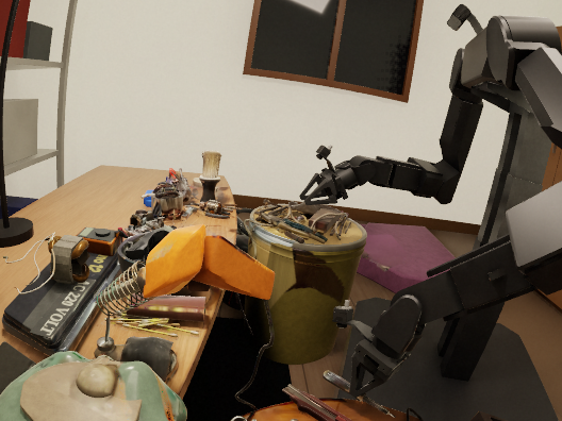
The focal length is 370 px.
[request] Point (393, 289) — depth?
[reply] Somewhere near 1.784 m.
[request] Point (522, 384) — depth?
[reply] Somewhere near 0.793 m.
[request] Point (417, 256) — depth?
[reply] Somewhere near 2.014 m.
[request] Point (149, 286) — depth?
[reply] Somewhere near 0.325 m.
